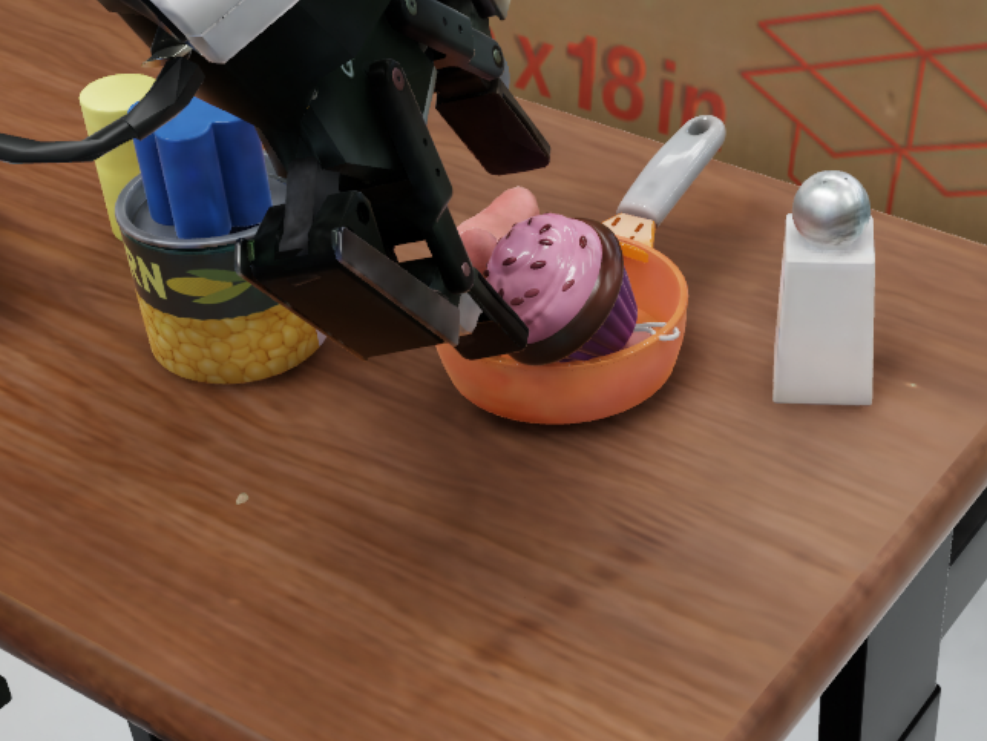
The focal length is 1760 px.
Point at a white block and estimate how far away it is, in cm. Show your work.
Location: (837, 342)
Edge pixels: (821, 404), (830, 170)
Size in the image = √((830 - 821)² + (404 - 170)²) = 234 px
Physical size ≈ 8.2 cm
Depth = focal length · physical size / size in the image = 1760 · 8.2 / 234 = 61.7 cm
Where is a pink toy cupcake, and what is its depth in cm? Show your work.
Location: (537, 261)
Edge pixels: (539, 215), (578, 360)
Size in the image = √((578 - 539)² + (360 - 215)²) = 150 px
Physical size ≈ 4.8 cm
Depth = focal length · physical size / size in the image = 1760 · 4.8 / 150 = 56.3 cm
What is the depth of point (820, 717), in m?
0.738
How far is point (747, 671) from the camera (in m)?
0.510
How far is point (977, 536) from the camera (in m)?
0.782
